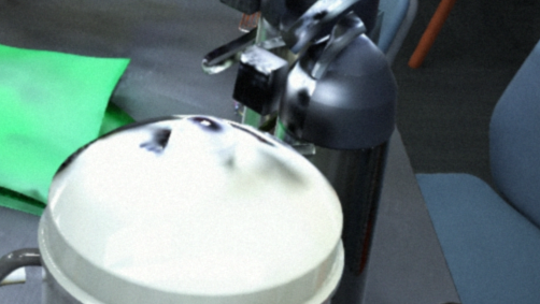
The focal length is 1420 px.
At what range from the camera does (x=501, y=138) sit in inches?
99.71

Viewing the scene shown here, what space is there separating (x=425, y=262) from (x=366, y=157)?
1.146ft

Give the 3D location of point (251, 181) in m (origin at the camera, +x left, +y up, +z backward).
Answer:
(0.013, -0.021, -1.009)

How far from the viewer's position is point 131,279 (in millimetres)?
962

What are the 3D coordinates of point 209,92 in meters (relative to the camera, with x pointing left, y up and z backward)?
(0.086, 0.084, -2.008)

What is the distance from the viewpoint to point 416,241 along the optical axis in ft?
5.792

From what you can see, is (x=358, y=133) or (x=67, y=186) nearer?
(x=67, y=186)

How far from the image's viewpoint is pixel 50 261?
3.346 ft

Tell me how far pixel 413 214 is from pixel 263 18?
0.373 meters

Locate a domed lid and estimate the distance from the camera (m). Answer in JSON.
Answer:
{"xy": [213, 240], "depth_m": 0.971}

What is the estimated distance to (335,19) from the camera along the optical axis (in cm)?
154.0

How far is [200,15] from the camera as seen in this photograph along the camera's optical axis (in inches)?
86.78

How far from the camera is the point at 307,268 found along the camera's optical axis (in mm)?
994

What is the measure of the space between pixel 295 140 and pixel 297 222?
419 mm

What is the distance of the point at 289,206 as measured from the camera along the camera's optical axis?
39.76 inches

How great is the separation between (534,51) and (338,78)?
1.183m

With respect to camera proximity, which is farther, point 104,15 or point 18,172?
point 104,15

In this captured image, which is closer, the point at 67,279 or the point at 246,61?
the point at 67,279
